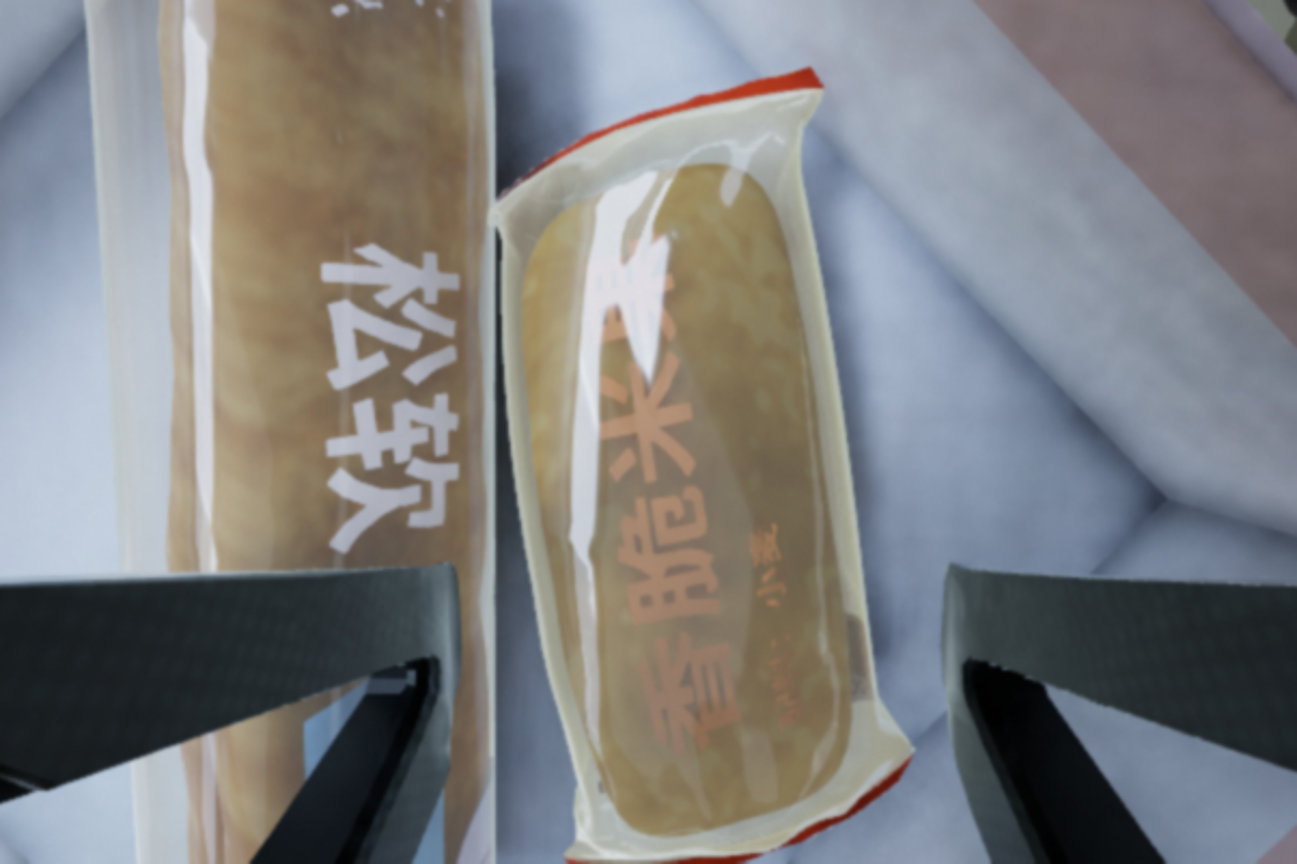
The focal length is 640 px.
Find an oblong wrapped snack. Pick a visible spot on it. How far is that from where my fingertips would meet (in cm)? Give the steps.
Where the fingertips would meet: at (694, 621), depth: about 7.4 cm
Oblong wrapped snack: at (696, 266), depth: about 7.9 cm
Forward = object depth - fingertip depth = 7.9 - 7.4 = 0.5 cm
Right of the fingertips: about 0.0 cm
Down from the fingertips: about -4.2 cm
Total distance = sqrt(forward^2 + right^2 + down^2) = sqrt(0.5^2 + 0.0^2 + (-4.2)^2) = 4.2 cm
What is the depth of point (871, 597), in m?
0.11
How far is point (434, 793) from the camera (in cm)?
6.3
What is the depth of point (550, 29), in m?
0.10
